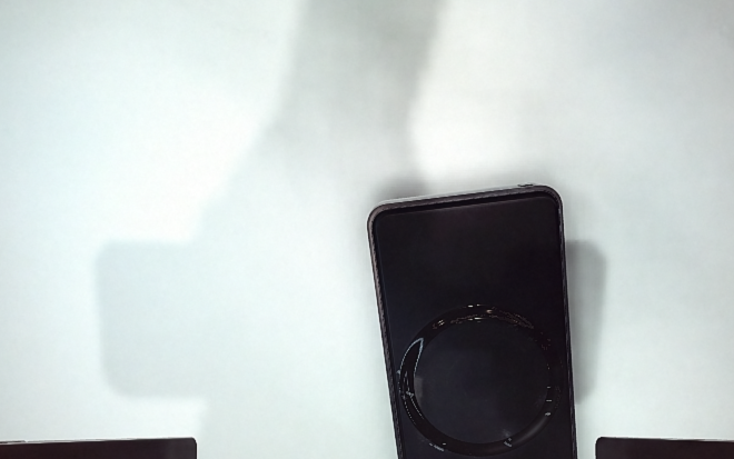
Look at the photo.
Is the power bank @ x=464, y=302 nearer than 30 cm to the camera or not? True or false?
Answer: true
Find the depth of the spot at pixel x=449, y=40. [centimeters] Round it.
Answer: 17 cm
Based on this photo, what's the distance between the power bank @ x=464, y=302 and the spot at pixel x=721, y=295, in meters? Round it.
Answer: 0.11 m
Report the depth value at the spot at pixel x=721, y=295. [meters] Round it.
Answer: 0.18 m
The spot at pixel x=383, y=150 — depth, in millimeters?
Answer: 180 mm
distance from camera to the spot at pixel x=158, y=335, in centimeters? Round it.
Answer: 20 cm
